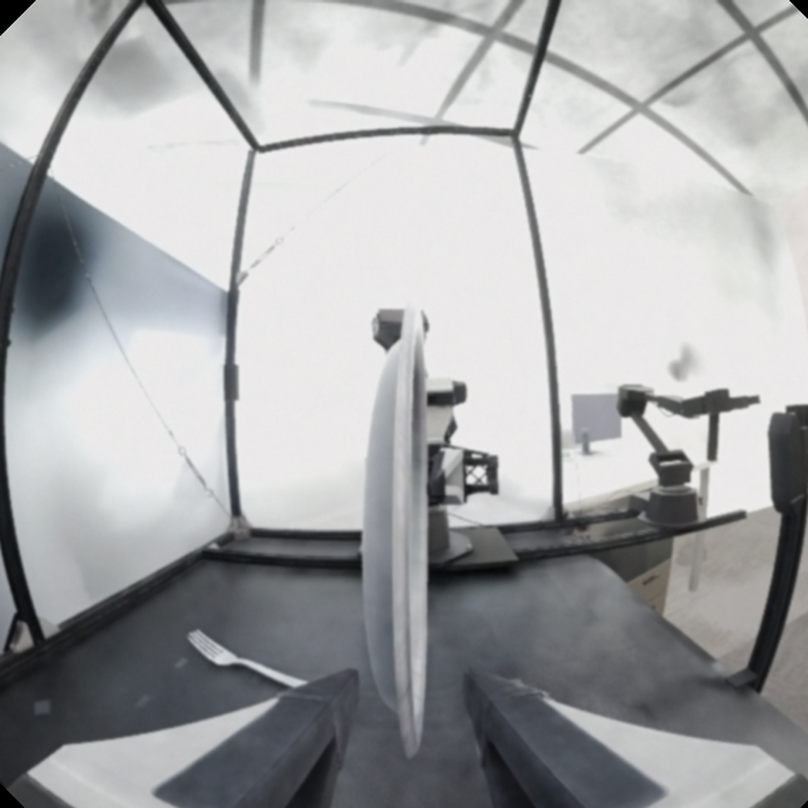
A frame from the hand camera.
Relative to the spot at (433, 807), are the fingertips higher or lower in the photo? higher
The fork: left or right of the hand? left
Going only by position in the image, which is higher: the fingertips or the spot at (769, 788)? the fingertips
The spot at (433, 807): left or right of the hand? right
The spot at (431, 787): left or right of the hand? right
